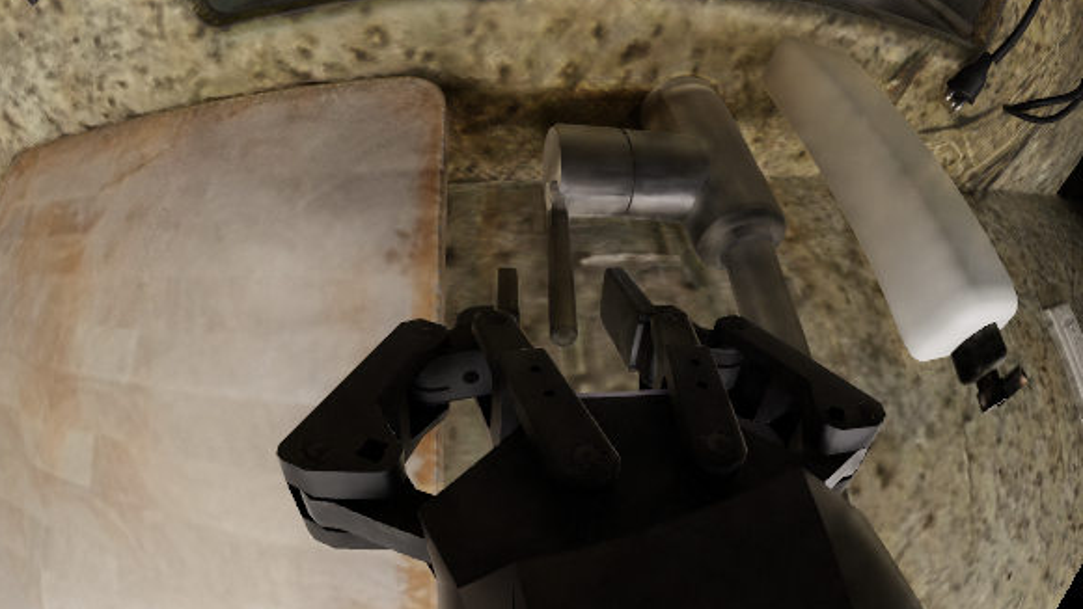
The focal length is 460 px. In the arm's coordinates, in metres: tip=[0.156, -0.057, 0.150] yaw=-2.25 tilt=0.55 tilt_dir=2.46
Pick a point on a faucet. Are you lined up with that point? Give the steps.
Faucet: at (683, 120)
Going straight down, the gripper lands at: (532, 102)
Error right in the picture: about 0.072 m
Error up in the picture: about 0.019 m, ignoring height (the point only appears below the landing spot because of the viewpoint)
Picture right, in the arm's axes = (cos(yaw), sin(yaw)) = (cos(-2.25), sin(-2.25)) = (-0.628, -0.778)
Picture up, in the arm's axes = (-sin(yaw), cos(yaw)) = (0.778, -0.628)
Move = error right * picture right + error up * picture up = 0.072 * (-0.628, -0.778) + 0.019 * (0.778, -0.628) = (-0.030, -0.068) m
New position = tip + move = (0.156, -0.057) + (-0.030, -0.068) = (0.126, -0.125) m
Length of the move = sqrt((-0.030)^2 + (-0.068)^2) = 0.074 m
Lined up (within 0.02 m)? 0.074 >= 0.02, so no
